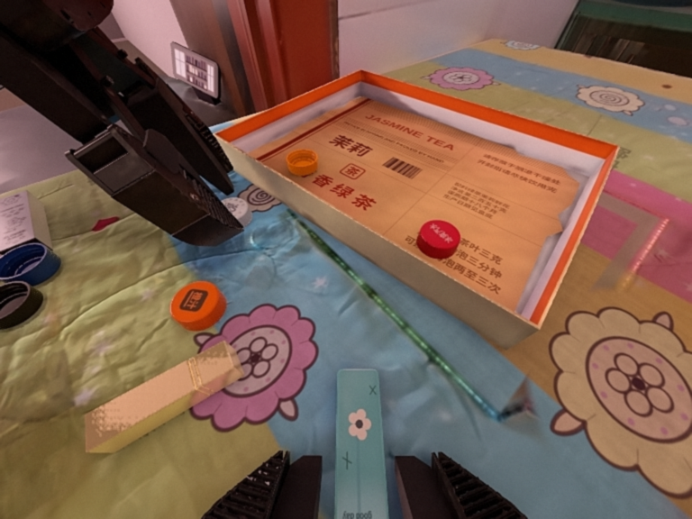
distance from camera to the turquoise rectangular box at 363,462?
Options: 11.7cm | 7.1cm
11.7cm

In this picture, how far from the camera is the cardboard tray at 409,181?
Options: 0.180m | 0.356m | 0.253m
0.253m

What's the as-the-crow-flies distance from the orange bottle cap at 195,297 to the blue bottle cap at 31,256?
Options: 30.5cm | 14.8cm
14.8cm

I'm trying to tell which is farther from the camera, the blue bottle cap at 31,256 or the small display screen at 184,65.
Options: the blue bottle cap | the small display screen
the small display screen

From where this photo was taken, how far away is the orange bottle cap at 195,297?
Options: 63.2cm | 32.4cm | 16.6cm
16.6cm

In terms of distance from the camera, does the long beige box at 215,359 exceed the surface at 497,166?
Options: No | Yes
No

